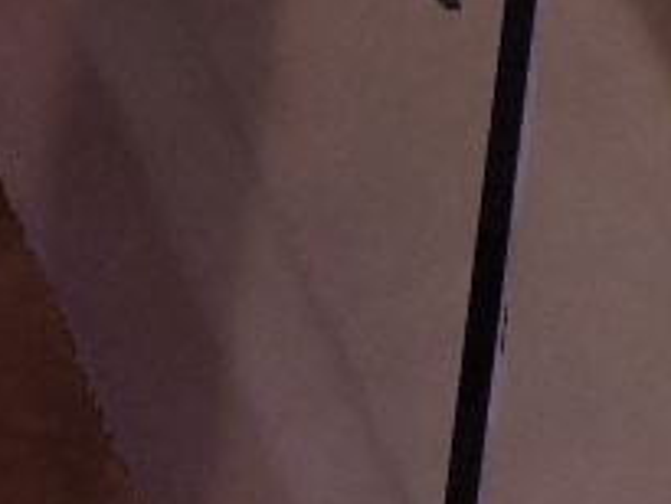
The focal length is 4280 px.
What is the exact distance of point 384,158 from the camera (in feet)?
2.965

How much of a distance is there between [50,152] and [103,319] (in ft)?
0.128

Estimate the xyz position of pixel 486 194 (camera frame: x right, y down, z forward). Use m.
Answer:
(0.027, -0.010, 0.770)

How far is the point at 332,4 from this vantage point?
3.002 ft

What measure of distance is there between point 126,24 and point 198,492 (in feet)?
0.345

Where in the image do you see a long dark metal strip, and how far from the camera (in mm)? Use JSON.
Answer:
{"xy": [515, 40], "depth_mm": 778}

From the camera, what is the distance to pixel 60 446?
1.785 meters

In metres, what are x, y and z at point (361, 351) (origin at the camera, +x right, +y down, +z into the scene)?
(0.005, 0.021, 0.891)

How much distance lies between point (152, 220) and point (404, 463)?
0.247ft

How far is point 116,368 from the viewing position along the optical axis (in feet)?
2.926

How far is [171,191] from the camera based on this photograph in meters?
0.904

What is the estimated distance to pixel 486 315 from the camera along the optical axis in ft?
2.502

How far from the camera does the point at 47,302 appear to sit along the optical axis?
1805mm

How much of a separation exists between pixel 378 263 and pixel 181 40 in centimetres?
6.6

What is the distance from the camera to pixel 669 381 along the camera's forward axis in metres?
0.886
